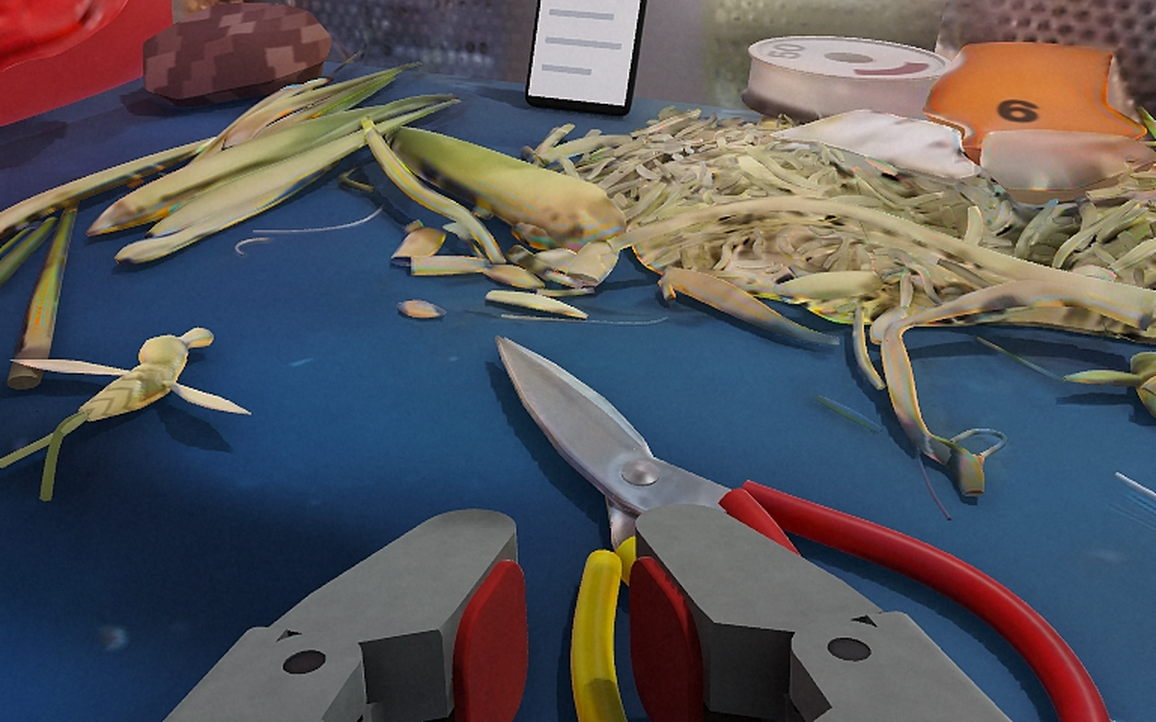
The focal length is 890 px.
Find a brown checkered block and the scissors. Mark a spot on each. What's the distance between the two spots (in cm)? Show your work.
Brown checkered block: at (209, 60), depth ≈ 58.4 cm
Scissors: at (652, 480), depth ≈ 24.6 cm
Gap in the image plane ≈ 34.7 cm
Depth gap = 58.4 − 24.6 = 33.8 cm
Distance = √(gap in the image plane² + depth gap²) = √(34.7² + 33.8²) = 48.4 cm
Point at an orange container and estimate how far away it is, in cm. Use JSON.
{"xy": [1063, 139], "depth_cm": 38.7}
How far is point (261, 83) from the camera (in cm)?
59.6
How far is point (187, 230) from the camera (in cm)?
39.8
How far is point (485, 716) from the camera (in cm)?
15.1
